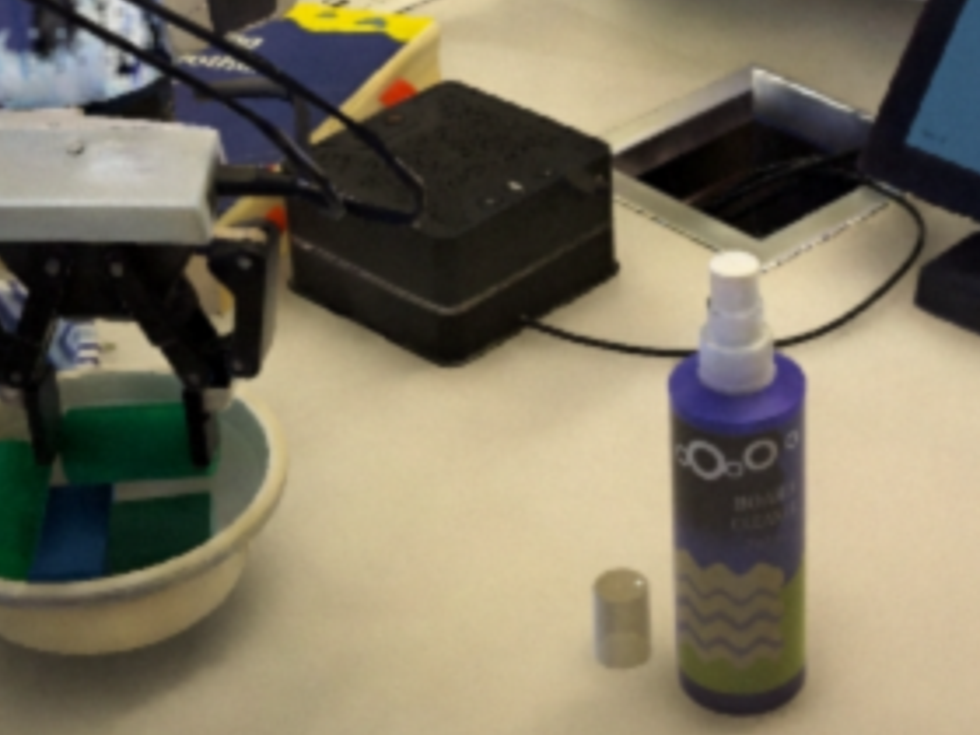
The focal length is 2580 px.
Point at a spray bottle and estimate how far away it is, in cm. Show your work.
Position in the image: (761, 621)
Edge pixels: (672, 486), (808, 482)
Size in the image = sqrt((808 - 672)^2 + (486 - 482)^2) = 136 px
True size ≈ 5.0 cm
Distance from the camera = focal length * true size / size in the image = 2580 * 5.0 / 136 = 94.9 cm
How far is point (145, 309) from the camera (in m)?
0.988
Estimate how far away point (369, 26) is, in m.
1.415
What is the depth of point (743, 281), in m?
0.906
